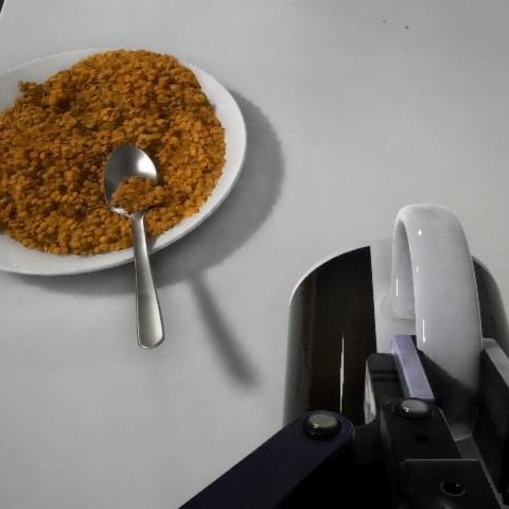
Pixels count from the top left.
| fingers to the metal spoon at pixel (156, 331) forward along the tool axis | 3.8in |
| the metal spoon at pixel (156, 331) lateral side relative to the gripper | left |
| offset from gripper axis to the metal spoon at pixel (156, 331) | left 4.1in; down 1.2in |
